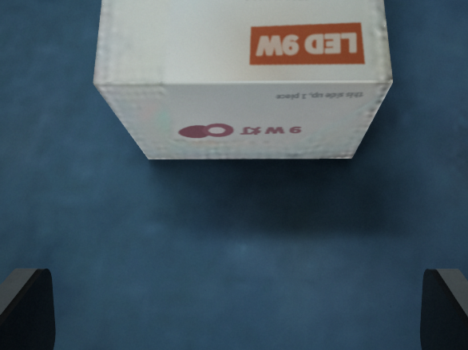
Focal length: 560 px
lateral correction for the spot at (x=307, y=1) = Right: 2cm
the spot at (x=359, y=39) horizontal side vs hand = Right
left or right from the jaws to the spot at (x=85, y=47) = Left
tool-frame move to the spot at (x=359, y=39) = Right: 4cm, then up: 6cm, then forward: 7cm
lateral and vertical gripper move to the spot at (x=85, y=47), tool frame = Left: 9cm, then up: 4cm
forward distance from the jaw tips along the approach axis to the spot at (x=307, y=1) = 8cm
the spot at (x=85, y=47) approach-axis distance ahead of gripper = 18cm
